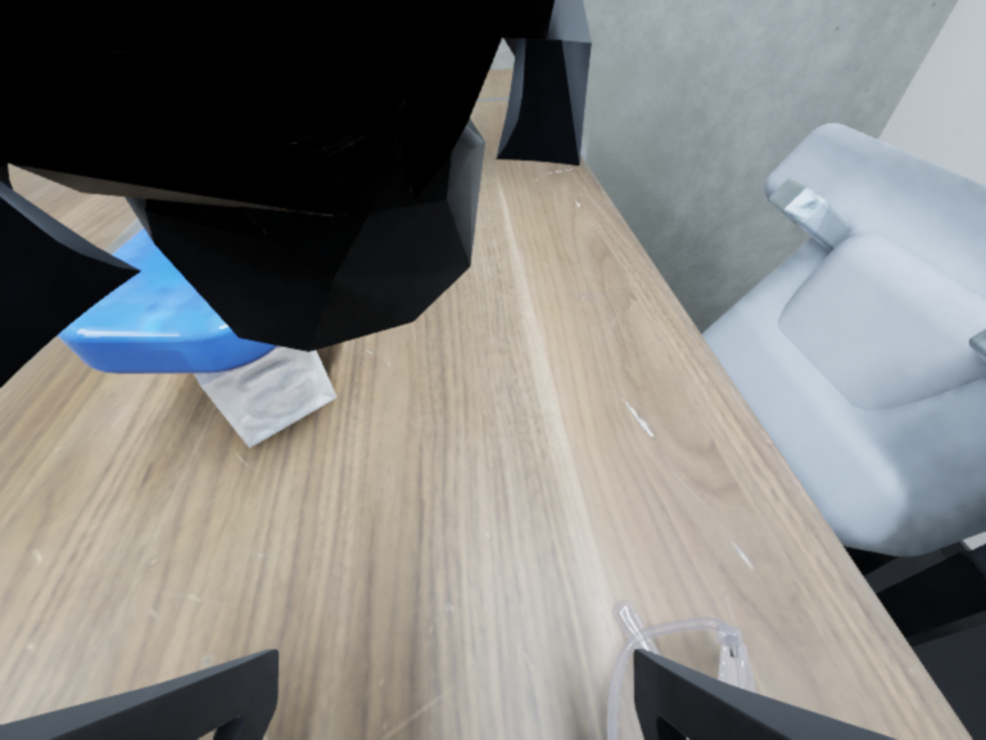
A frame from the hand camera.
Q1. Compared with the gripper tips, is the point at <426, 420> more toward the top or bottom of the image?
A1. The point at <426, 420> is nearer the top of the image than the gripper tips.

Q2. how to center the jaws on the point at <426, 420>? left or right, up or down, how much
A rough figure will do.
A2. About 3 centimeters left and 5 centimeters up.

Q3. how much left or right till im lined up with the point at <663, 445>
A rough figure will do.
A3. 10 centimeters right.

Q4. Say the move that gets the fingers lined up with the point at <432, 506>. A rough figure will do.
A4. Jog 2 centimeters left and 1 centimeter up.

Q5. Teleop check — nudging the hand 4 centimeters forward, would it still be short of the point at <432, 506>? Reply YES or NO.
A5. YES

